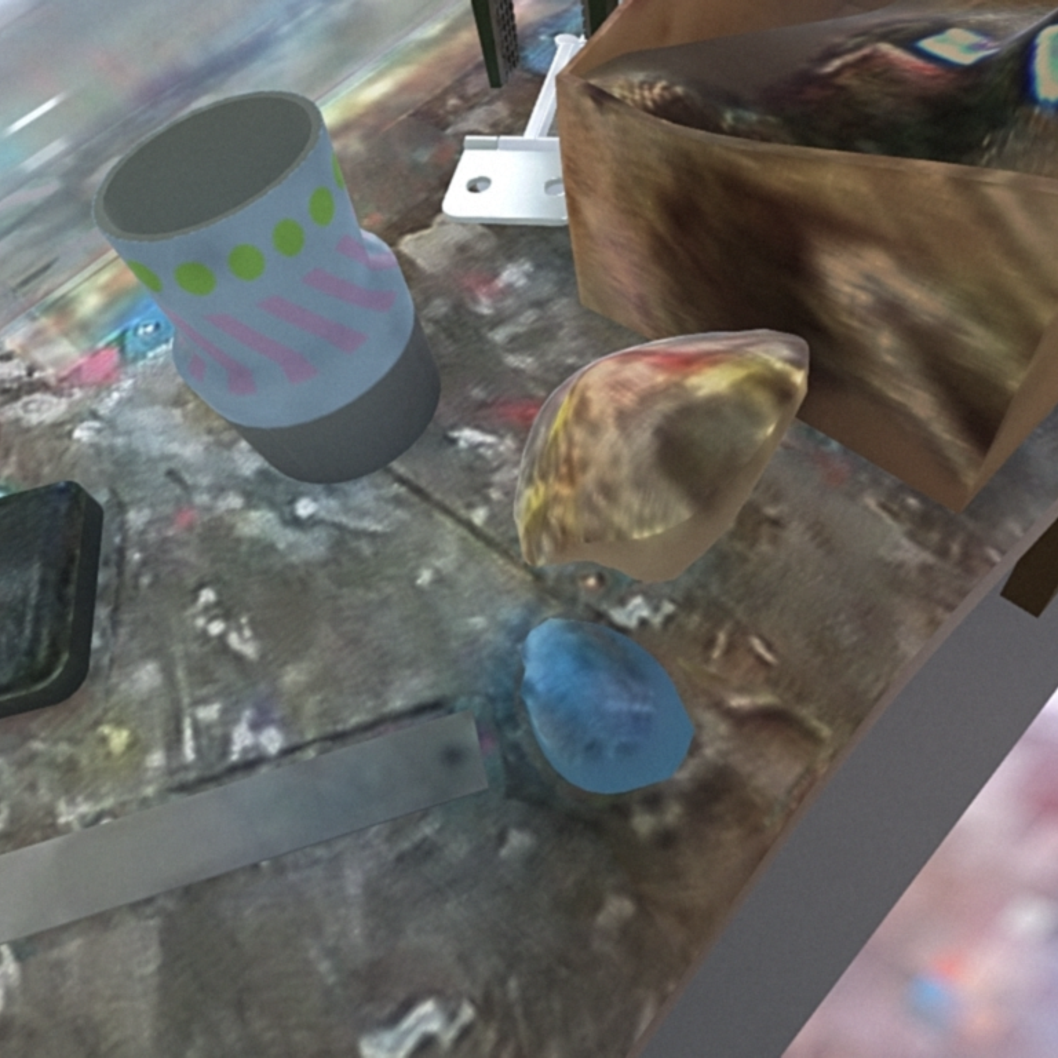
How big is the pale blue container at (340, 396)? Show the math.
Physical size ≈ 12.3 cm
Opposite edges: (181, 115), (365, 475)
Size in pixels = √((365 - 181)² + (475 - 115)²) = 404 px
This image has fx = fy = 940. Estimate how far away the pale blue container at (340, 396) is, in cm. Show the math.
Distance = focal length × physical size / size in pixels = 940 × 12.3 / 404 = 28.6 cm
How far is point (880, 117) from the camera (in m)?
0.302
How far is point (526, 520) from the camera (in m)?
0.281
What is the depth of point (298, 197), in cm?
26.0
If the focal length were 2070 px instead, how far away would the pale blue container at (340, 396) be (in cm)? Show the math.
Distance = focal length × physical size / size in pixels = 2070 × 12.3 / 404 = 63.0 cm
